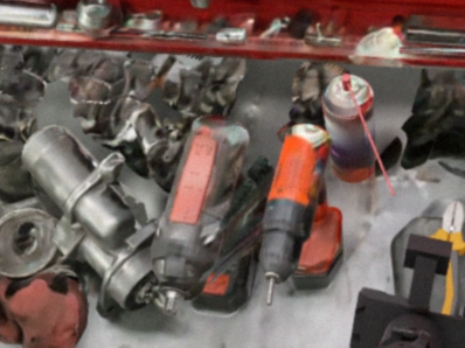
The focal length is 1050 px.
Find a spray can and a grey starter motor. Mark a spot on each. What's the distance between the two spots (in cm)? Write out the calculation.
Spray can: pixel (342, 112), depth ≈ 115.5 cm
Grey starter motor: pixel (122, 237), depth ≈ 113.7 cm
Difference in the image plane ≈ 27.4 cm
Depth difference = 115.5 - 113.7 = 1.8 cm
Total distance = √(difference in the image plane² + depth difference²) = √(27.4² + 1.8²) = 27.5 cm
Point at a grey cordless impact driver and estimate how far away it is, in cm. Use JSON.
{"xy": [196, 216], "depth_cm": 103.6}
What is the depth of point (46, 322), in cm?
115.4
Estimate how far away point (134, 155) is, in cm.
123.1
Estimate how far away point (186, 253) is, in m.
1.021
